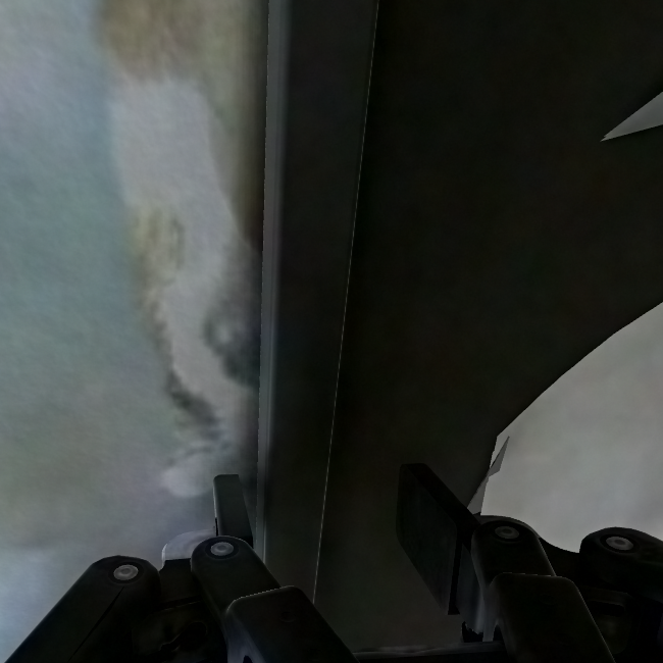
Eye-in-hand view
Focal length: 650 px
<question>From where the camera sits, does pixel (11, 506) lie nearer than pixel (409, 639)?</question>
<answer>yes</answer>
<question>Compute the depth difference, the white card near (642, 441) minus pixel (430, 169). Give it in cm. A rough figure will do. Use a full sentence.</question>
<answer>The depth gap between pixel (430, 169) and the farther white card near (642, 441) is 8 centimetres.</answer>
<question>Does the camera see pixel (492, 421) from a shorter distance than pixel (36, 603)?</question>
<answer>no</answer>
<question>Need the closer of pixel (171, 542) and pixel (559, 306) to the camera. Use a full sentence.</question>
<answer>Of pixel (171, 542) and pixel (559, 306), the camera is closer to pixel (171, 542).</answer>
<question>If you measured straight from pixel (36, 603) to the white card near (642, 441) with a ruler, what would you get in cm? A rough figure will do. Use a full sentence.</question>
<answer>The straight-line distance between pixel (36, 603) and the white card near (642, 441) is 19 centimetres.</answer>
